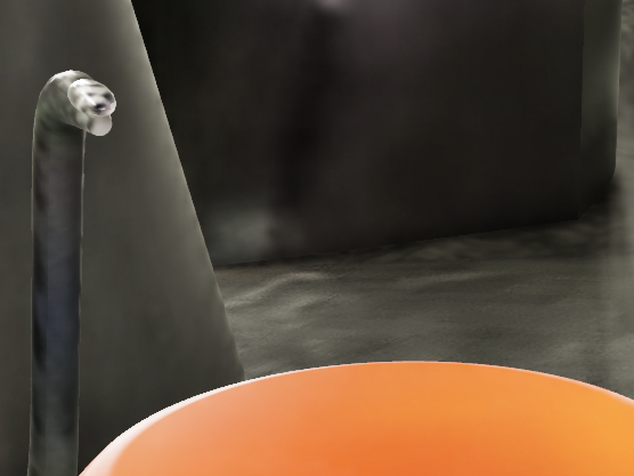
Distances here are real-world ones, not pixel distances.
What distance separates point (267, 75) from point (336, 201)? ~4.9cm.
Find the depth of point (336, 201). ~85.7cm.
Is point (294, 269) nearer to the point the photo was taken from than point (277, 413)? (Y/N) N.
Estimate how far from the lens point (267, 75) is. ~83.6cm.
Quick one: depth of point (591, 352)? ~77.5cm.
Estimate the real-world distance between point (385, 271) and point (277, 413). ~55.2cm.
